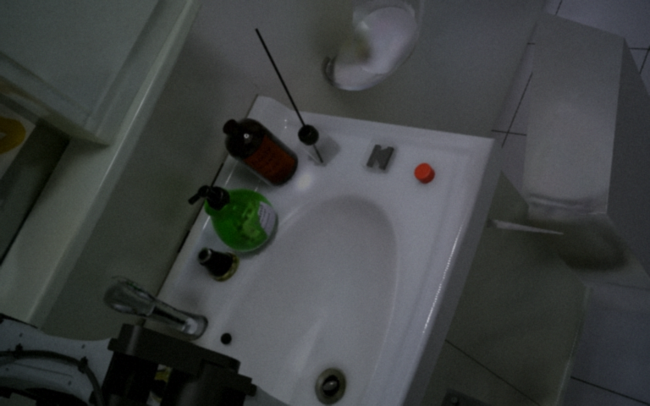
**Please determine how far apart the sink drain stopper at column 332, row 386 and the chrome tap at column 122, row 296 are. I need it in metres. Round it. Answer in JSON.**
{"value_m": 0.4}

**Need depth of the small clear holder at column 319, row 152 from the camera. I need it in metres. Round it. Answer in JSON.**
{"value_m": 1.2}

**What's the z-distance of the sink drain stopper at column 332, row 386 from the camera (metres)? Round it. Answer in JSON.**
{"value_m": 1.2}

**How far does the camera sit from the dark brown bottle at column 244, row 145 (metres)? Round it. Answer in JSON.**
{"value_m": 1.2}

